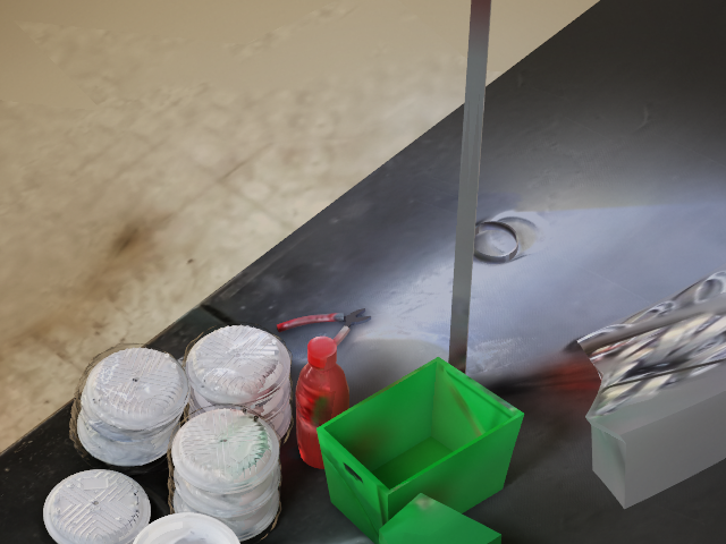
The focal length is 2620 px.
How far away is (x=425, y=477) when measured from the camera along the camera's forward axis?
4053mm

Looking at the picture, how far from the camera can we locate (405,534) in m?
3.975

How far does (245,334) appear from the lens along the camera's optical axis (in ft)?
13.935

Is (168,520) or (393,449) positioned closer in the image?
(168,520)

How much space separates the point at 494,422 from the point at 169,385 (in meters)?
0.520

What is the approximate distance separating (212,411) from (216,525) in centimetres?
22.7

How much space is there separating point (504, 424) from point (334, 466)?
0.276 metres

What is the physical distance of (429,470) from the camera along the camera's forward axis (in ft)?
13.269

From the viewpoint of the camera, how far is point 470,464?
4121 mm

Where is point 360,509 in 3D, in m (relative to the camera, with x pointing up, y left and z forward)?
(-0.376, 0.004, 4.142)

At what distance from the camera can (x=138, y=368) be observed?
13.778 feet

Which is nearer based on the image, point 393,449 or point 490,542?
point 490,542

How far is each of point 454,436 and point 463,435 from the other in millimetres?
23

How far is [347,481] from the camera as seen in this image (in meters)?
4.116

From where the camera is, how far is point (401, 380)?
13.681 ft

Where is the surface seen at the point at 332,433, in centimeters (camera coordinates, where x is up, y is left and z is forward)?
(-25.4, 4.7, 412.4)
